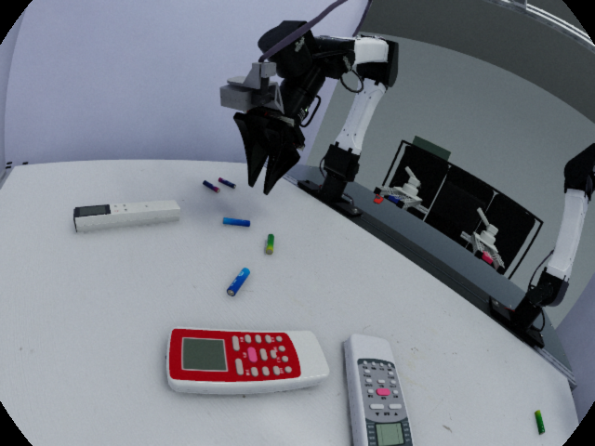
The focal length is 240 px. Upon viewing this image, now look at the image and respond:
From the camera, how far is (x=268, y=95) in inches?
9.30

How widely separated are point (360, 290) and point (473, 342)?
22.4cm

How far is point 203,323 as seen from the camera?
7.45 inches

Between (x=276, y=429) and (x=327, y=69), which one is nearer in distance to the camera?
(x=276, y=429)

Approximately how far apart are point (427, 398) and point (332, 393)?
4.42 inches

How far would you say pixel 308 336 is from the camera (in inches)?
7.68

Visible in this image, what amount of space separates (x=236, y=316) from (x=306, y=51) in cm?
32.7

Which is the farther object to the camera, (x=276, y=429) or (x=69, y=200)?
(x=69, y=200)

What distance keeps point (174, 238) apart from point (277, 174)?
0.586ft

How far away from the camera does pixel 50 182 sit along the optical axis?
0.809 feet

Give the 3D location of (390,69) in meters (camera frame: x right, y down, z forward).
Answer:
(0.218, -0.359, 0.447)

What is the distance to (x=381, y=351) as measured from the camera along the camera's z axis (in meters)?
0.204

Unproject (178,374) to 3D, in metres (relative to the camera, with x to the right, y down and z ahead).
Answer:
(-0.079, 0.101, 0.123)

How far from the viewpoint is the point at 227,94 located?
0.231 m

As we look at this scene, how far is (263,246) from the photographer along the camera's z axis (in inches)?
13.36

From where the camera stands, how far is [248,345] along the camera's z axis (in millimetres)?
167

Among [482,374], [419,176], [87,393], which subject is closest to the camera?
[87,393]
